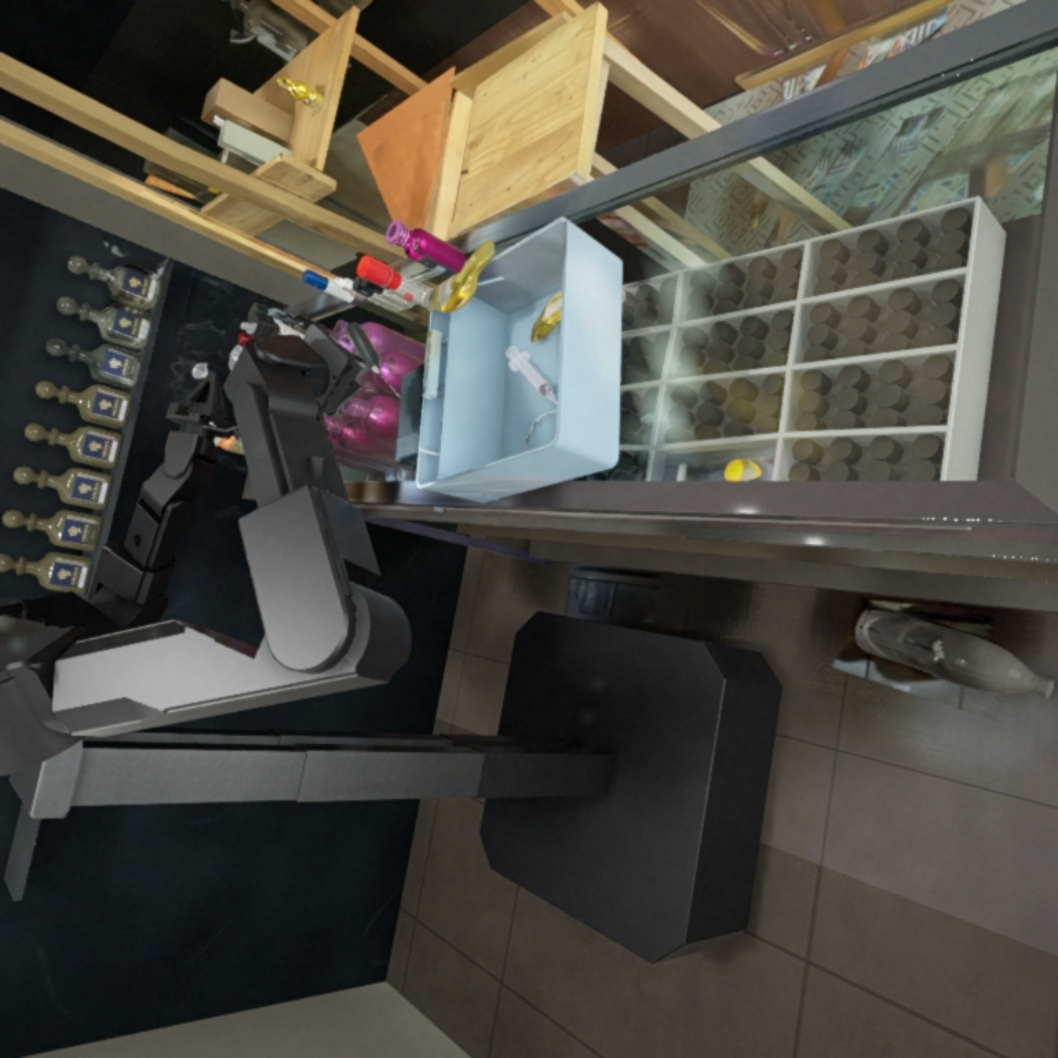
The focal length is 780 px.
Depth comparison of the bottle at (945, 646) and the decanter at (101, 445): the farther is the decanter.
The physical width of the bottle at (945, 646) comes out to 0.1 meters.
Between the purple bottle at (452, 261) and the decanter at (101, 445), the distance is 1.0 meters.
